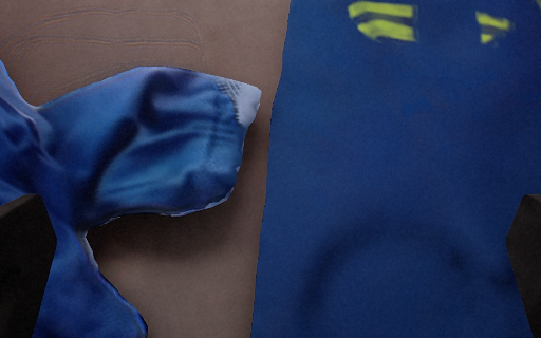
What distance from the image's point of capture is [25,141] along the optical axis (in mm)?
333

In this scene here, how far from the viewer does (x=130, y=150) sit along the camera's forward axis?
14.01 inches

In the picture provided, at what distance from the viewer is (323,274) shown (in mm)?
337

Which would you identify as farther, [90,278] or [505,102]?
[505,102]

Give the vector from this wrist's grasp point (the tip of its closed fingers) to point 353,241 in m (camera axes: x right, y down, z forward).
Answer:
(0.058, 0.042, 0.246)

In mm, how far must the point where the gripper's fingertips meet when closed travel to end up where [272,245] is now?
243

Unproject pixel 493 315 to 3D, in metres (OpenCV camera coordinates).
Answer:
(0.146, 0.096, 0.312)

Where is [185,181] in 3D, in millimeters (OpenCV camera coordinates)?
(-64, 9, 360)

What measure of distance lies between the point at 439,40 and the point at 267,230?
266 millimetres

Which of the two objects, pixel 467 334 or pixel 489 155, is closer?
pixel 467 334

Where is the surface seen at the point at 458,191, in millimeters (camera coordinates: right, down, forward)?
(142, 17, 361)

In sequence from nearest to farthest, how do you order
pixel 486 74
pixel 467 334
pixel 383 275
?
pixel 467 334, pixel 383 275, pixel 486 74

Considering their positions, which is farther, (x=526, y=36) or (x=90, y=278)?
(x=526, y=36)

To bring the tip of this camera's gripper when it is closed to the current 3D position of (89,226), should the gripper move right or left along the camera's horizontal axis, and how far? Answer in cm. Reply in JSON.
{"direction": "left", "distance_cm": 13.2}

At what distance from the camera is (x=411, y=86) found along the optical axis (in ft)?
1.377

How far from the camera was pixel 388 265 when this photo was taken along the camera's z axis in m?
0.342

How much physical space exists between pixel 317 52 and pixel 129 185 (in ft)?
0.687

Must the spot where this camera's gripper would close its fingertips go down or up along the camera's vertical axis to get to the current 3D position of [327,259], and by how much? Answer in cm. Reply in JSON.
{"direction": "down", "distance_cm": 5.4}

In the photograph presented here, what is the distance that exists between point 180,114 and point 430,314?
0.245 m

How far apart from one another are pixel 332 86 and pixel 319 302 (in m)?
0.188

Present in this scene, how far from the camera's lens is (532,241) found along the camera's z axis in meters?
0.095

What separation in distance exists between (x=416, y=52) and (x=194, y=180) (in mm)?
246

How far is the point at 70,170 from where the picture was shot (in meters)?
0.356

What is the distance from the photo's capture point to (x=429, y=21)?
480mm

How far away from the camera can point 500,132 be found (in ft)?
1.281

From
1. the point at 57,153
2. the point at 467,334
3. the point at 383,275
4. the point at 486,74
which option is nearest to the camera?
the point at 467,334

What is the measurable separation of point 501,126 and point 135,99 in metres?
0.298
